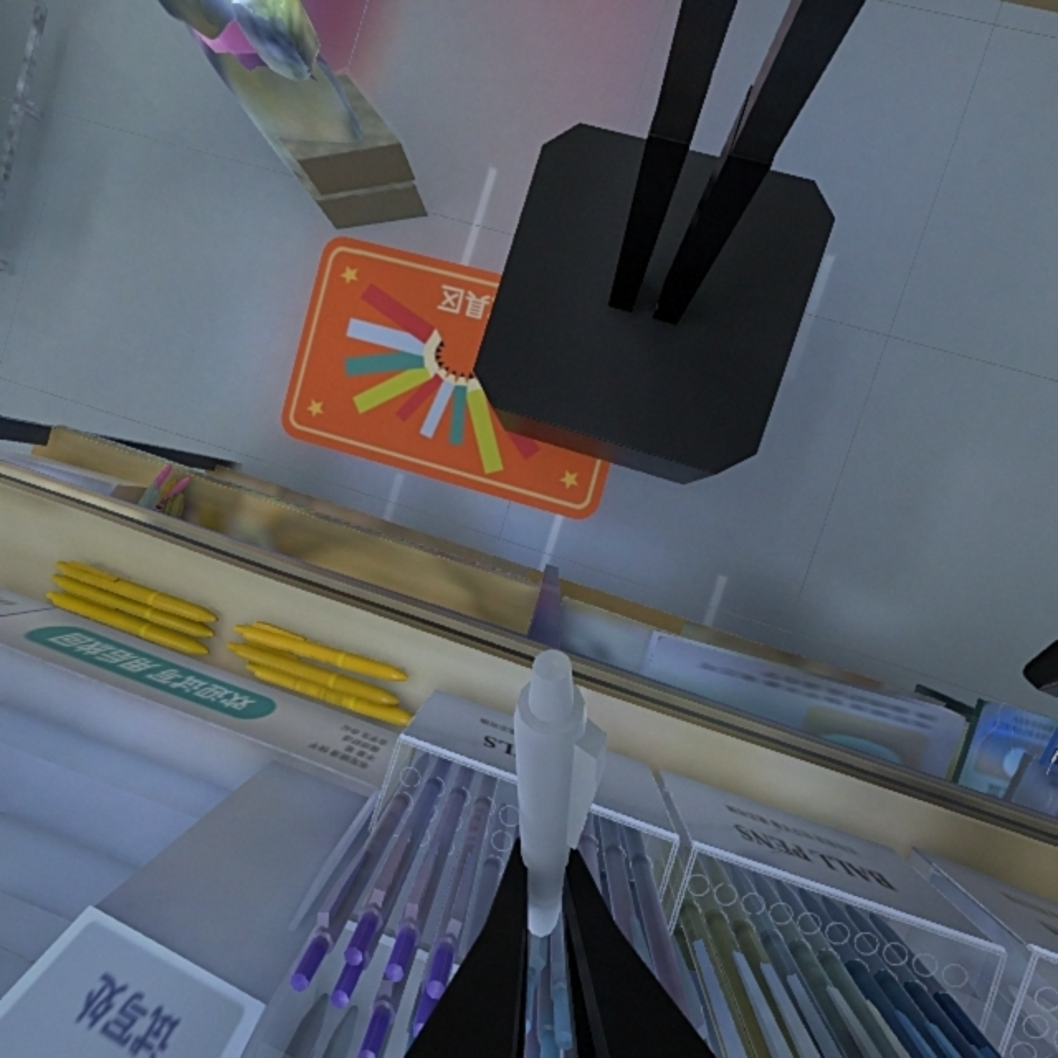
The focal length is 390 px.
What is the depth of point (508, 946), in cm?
7.1
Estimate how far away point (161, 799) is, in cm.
23.9
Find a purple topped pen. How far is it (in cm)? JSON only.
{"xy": [452, 941], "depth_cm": 15.0}
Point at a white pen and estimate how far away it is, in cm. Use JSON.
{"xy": [569, 748], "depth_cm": 6.1}
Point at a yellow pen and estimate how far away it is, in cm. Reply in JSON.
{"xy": [381, 668], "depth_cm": 29.2}
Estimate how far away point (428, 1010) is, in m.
0.142
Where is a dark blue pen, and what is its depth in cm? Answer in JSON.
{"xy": [977, 1040], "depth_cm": 19.4}
